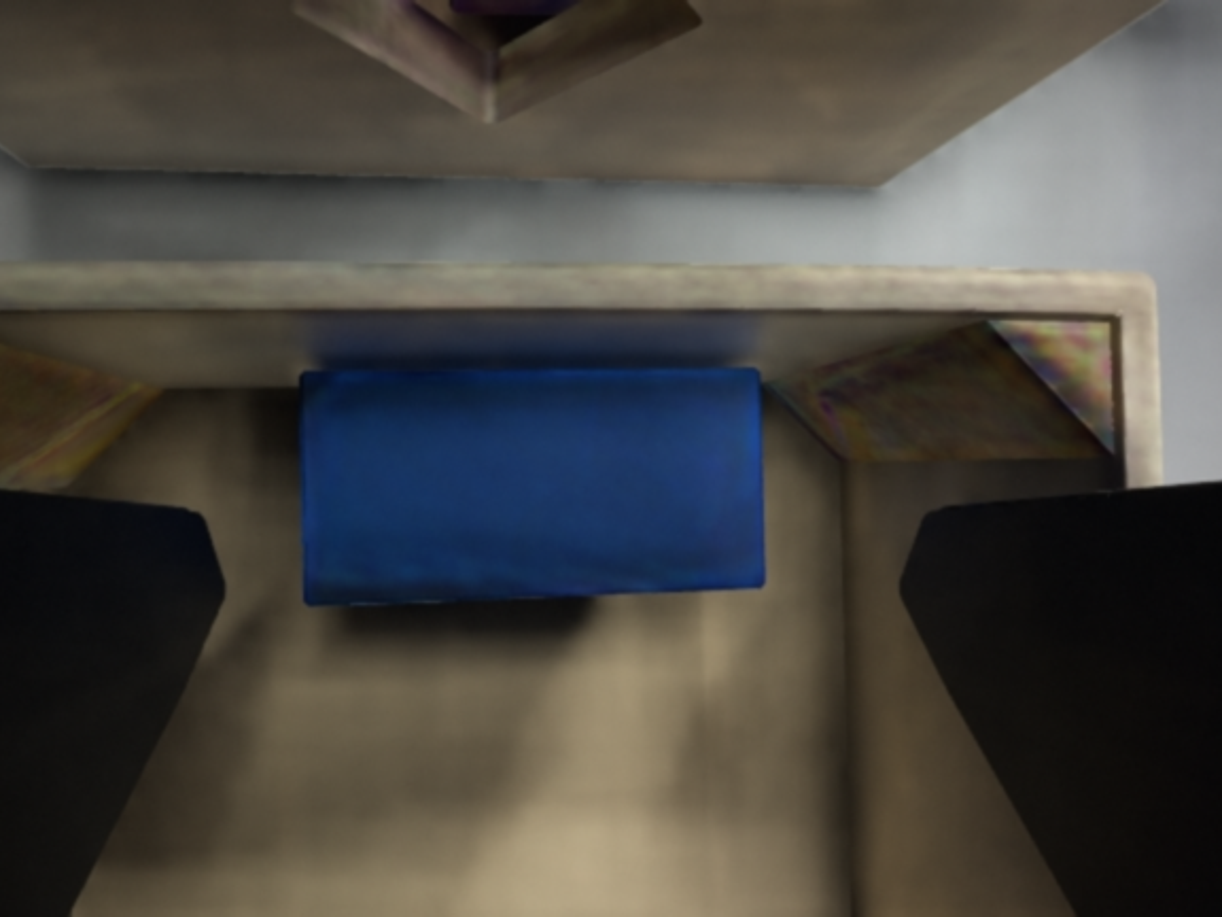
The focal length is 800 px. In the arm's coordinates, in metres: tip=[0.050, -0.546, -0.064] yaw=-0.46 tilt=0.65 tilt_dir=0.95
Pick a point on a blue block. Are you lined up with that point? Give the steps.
Blue block: pixel (438, 510)
Where the gripper would land if it went straight down: (547, 536)
Offset right in the image ≈ -0.014 m
Offset up in the image ≈ 0.003 m
Image right, in the arm's axes = (cos(yaw), sin(yaw)) = (cos(-0.46), sin(-0.46)) = (0.896, -0.444)
Image up, in the arm's axes = (-sin(yaw), cos(yaw)) = (0.444, 0.896)
Move = offset right × image right + offset up × image up = -0.014 × (0.896, -0.444) + 0.003 × (0.444, 0.896) = (-0.011, 0.009) m
New position = tip + move = (0.050, -0.546) + (-0.011, 0.009) = (0.039, -0.537) m
Length of the move = √((-0.011)² + 0.009²) = 0.014 m
Lined up (within 0.02 m)? 0.014 < 0.02, so yes
